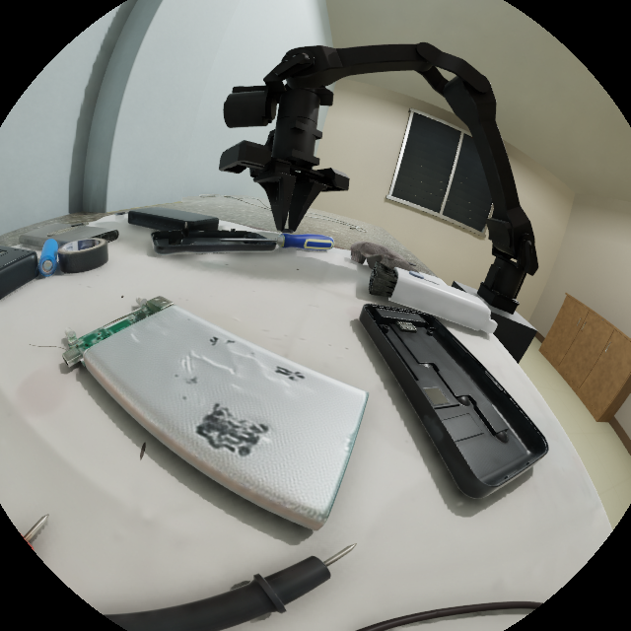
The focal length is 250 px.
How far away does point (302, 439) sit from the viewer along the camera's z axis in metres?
0.072

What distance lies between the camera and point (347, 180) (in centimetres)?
33.8

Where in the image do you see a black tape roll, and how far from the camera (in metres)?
[83,259], 0.138 metres

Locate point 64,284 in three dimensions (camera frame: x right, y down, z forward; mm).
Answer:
(-188, -23, 122)

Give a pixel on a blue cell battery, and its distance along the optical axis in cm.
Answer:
(48, 256), 11.6 cm

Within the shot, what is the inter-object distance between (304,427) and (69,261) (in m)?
0.215

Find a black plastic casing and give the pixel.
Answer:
(416, 344)

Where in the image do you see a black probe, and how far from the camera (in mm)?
[311,569], 37 mm

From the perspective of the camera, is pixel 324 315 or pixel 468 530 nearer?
pixel 468 530

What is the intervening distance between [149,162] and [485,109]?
0.642 meters

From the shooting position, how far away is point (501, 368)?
0.168 meters

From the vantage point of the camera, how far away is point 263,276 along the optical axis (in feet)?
0.706

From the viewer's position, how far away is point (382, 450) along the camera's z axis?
0.284 feet

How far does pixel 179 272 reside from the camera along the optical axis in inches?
7.24

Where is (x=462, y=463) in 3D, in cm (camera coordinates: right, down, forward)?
(5.5, 5.6, 7.2)

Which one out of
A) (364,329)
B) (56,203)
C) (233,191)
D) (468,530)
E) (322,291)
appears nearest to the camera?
(468,530)

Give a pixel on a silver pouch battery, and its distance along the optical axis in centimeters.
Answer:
[283, 445], 6.8 centimeters

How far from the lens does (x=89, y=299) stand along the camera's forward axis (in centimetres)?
11.8

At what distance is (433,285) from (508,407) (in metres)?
0.136

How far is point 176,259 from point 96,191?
1.277 ft

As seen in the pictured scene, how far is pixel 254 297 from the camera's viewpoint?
17.6cm

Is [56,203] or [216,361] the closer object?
[216,361]
